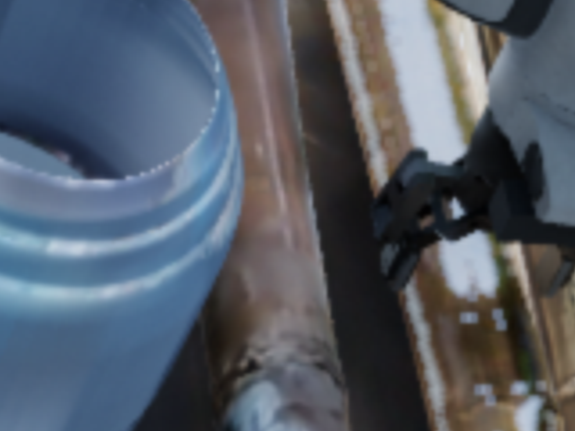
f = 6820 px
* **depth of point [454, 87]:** 3.98 meters.
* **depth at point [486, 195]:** 3.83 meters.
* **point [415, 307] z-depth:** 3.90 meters.
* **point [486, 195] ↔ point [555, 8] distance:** 0.17 meters.
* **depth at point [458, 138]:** 3.95 meters.
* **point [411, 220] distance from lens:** 3.85 meters.
